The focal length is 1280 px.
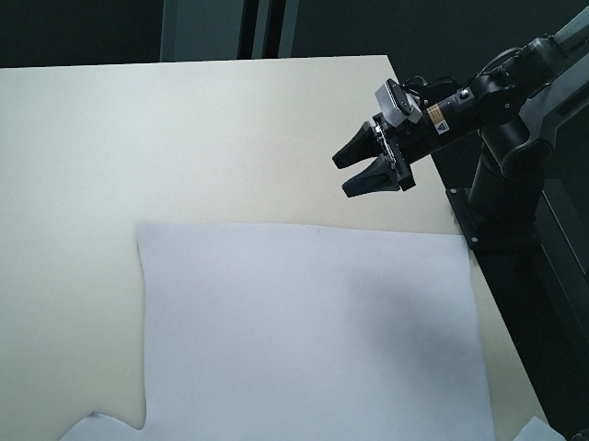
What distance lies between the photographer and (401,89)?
1731 mm

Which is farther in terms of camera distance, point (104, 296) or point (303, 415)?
point (104, 296)

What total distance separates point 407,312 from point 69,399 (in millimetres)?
478

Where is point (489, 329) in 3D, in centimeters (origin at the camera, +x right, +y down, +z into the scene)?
(26.7, 15.0, 176.3)

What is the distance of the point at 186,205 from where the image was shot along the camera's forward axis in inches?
73.37

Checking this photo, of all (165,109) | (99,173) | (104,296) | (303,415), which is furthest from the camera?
(165,109)

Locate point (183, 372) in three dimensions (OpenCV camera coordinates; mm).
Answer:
(-141, 194, 1636)

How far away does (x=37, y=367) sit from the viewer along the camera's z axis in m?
1.613

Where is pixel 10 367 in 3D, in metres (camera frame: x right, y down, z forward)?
(-0.357, 0.184, 1.609)

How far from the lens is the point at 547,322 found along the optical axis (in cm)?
194.0

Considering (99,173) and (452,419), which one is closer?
(452,419)

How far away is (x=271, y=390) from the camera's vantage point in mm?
1633

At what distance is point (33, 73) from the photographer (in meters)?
2.038

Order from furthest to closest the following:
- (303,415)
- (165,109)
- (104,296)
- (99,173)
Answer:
(165,109), (99,173), (104,296), (303,415)

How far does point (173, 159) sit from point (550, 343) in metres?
0.627

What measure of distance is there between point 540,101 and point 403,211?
0.891ft

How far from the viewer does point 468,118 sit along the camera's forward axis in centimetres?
172.0

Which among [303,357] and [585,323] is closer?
[303,357]

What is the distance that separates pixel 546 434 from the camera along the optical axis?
1.640 meters

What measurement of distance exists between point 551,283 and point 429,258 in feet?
0.605

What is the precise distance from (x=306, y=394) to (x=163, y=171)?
455mm

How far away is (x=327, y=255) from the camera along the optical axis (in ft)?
5.982

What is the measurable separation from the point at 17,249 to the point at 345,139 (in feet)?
1.823
